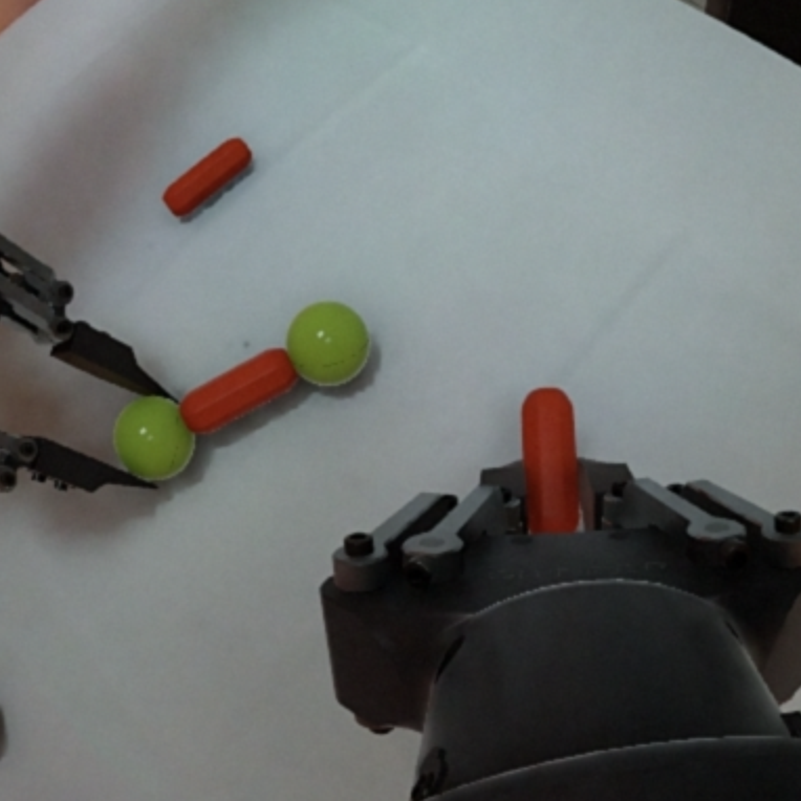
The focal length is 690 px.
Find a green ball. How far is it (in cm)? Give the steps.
Location: (313, 336)
Opposite edges: (298, 312), (358, 373)
Apparent size = √((358 − 298)² + (373 − 312)²) = 86 px
Actual size ≈ 3.4 cm
Distance = focal length × actual size ÷ apparent size = 690 × 3.4 ÷ 86 = 27.3 cm
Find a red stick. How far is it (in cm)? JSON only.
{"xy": [258, 376], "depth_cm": 25.8}
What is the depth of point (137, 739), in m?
0.22
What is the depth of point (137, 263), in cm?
31.3
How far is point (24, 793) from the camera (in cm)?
20.2
